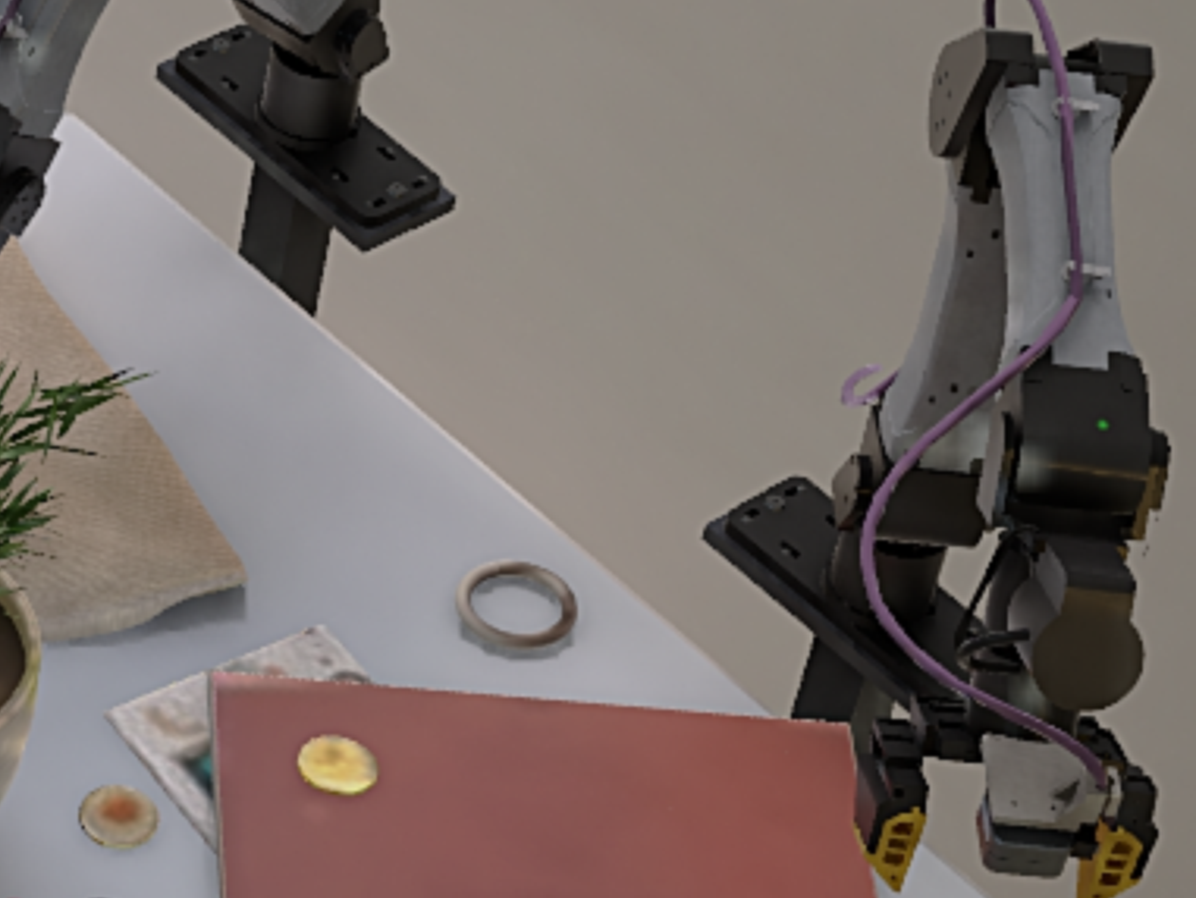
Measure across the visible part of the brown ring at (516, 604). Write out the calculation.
True size ≈ 7.4 cm
Edges: (455, 604), (577, 604)
Size in pixels = 577 - 455 = 122 px
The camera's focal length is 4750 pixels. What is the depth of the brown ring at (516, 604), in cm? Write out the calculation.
Distance from the camera = focal length * true size / size in pixels = 4750 * 7.4 / 122 = 288.1 cm
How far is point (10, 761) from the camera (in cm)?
254.7
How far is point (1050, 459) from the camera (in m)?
2.398
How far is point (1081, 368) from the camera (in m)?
2.419
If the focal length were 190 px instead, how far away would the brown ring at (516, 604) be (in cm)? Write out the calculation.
Distance from the camera = focal length * true size / size in pixels = 190 * 7.4 / 122 = 11.5 cm
